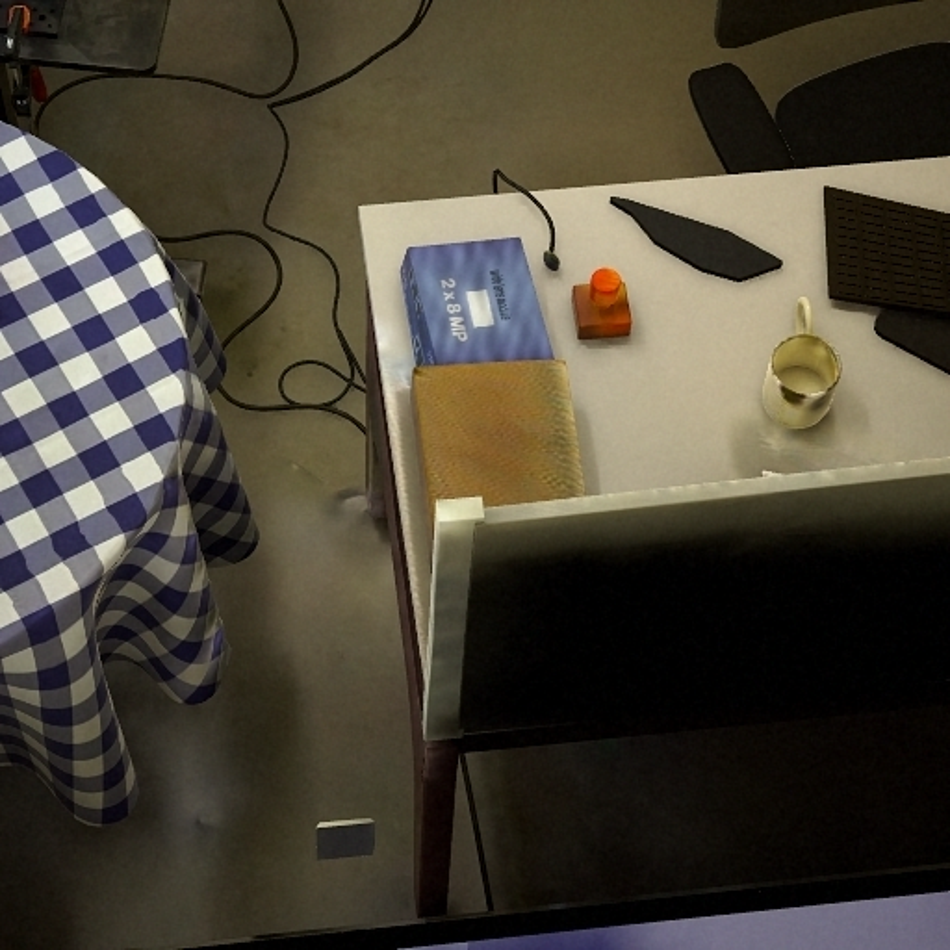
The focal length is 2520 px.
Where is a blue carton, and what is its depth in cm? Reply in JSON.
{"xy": [498, 294], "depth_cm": 326.0}
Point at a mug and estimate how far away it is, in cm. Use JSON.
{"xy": [808, 399], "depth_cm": 319.5}
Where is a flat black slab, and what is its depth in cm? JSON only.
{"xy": [737, 262], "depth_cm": 336.5}
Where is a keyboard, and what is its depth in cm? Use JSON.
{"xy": [878, 231], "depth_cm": 338.7}
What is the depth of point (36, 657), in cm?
311.1
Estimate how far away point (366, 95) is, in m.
4.415
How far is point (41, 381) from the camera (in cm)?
324.8
